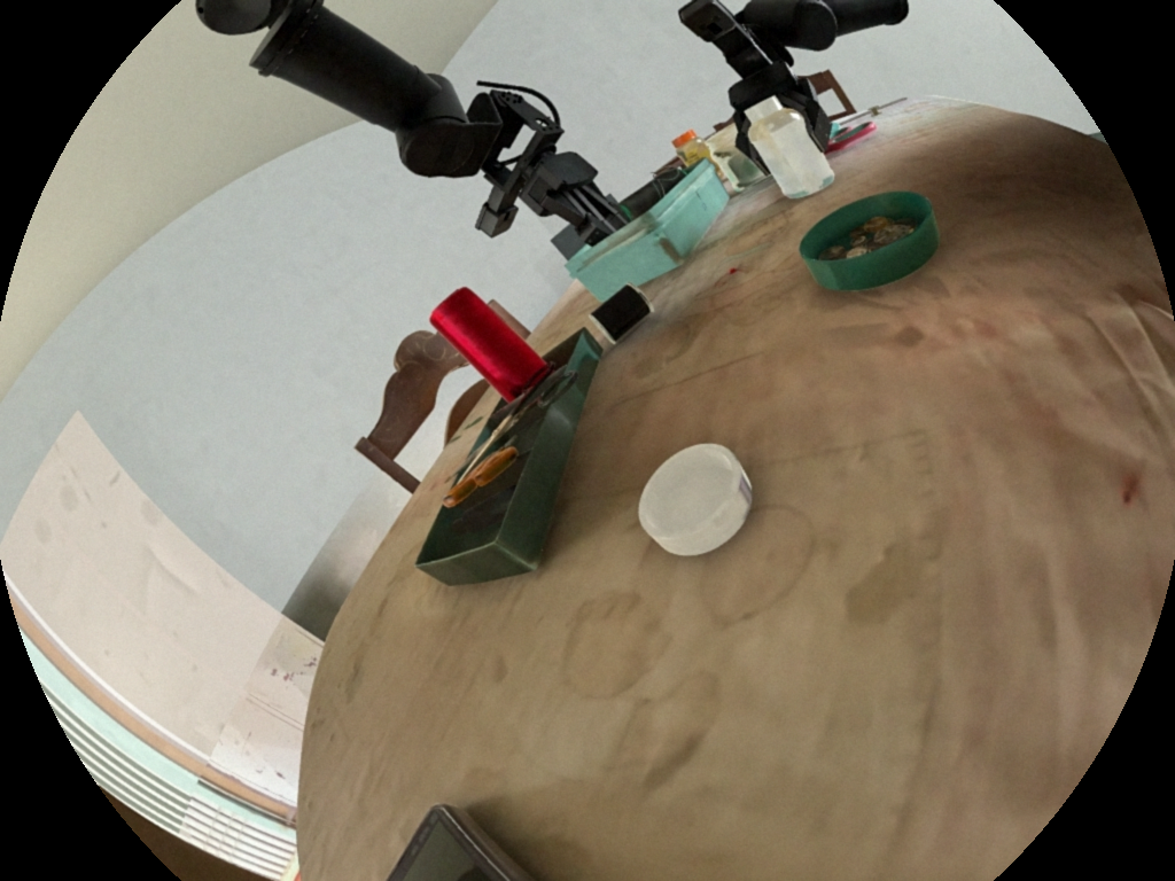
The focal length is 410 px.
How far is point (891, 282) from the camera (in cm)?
15.0
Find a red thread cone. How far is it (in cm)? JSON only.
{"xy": [473, 328], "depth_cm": 30.0}
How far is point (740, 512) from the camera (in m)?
0.129
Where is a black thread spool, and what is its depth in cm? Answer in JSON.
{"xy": [636, 306], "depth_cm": 32.3}
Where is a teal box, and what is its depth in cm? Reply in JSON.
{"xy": [697, 197], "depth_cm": 40.2}
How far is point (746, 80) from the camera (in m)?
0.301
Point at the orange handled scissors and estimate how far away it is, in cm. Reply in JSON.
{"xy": [468, 484], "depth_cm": 22.2}
